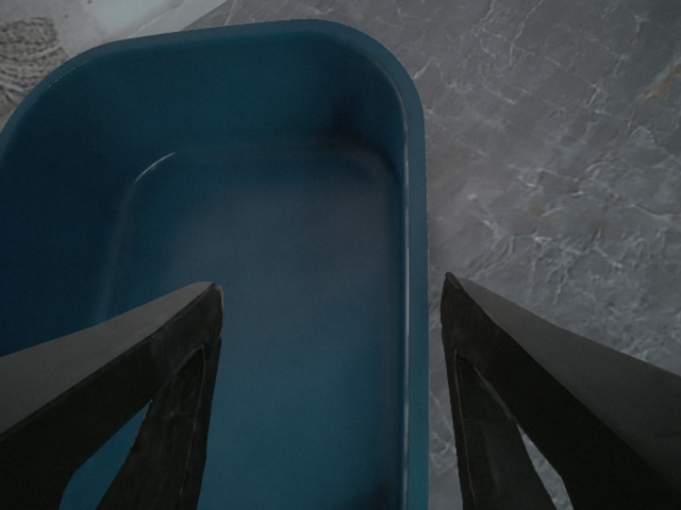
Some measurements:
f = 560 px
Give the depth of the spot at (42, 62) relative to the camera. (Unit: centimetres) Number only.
33.1
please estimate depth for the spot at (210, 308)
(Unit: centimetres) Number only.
10.0
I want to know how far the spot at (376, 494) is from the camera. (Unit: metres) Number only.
0.207
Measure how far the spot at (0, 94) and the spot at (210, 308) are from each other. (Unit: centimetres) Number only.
31.3
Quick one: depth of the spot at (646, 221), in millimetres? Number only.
221
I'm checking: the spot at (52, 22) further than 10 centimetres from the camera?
Yep
